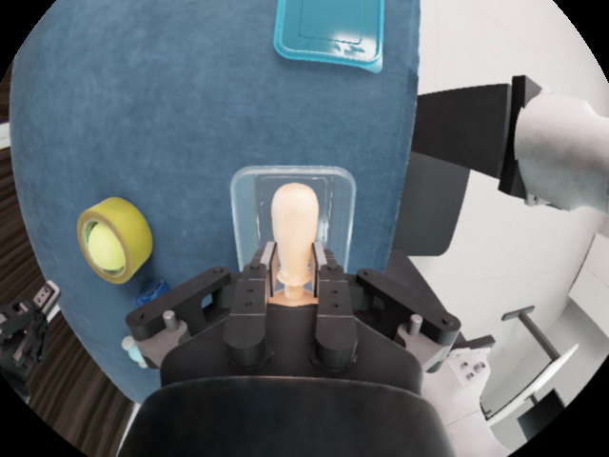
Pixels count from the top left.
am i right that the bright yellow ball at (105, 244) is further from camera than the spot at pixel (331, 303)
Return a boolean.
True
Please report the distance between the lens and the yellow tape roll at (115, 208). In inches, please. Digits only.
8.4
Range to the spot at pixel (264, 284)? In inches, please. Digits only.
3.6
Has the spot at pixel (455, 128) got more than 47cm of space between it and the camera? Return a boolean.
False
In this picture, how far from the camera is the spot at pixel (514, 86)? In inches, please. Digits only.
7.0
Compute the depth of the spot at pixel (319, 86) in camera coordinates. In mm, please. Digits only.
197
